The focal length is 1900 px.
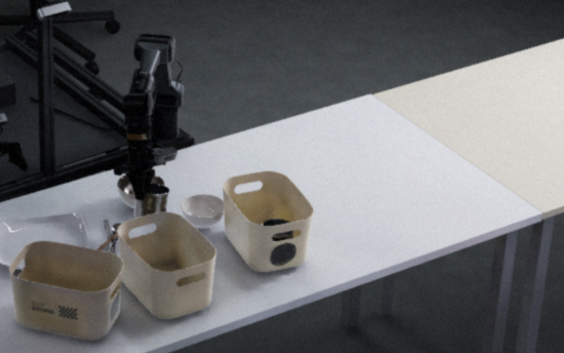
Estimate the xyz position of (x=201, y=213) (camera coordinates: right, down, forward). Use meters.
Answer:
(-0.205, 0.095, 4.837)

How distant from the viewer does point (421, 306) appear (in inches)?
231.36

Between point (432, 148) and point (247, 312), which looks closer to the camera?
point (247, 312)

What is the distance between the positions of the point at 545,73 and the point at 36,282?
196.6 cm

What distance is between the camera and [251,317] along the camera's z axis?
4486 millimetres

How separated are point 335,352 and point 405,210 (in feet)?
2.823

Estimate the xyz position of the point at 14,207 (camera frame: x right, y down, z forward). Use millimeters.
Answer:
(-683, 80, 4845)

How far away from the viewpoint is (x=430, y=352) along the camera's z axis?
18.598 ft

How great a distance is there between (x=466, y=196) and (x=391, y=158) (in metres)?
0.263

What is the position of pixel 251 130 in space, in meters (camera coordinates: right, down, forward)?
(-0.084, -0.126, 5.247)

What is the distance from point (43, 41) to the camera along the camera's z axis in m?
4.842

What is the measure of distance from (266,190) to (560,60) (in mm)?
1324

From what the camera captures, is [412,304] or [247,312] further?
[412,304]

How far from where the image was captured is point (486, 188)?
198.36 inches

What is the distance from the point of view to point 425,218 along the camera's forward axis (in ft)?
16.059

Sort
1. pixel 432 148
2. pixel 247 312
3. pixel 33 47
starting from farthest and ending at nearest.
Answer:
1. pixel 33 47
2. pixel 432 148
3. pixel 247 312

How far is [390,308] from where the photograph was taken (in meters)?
5.821

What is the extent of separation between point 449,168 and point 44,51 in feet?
3.708

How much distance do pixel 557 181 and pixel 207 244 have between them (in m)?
1.107

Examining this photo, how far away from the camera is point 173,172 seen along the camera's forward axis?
16.508 feet

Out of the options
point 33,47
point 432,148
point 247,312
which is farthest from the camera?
point 33,47

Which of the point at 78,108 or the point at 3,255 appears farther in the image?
the point at 78,108

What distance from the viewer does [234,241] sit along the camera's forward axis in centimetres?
470.7
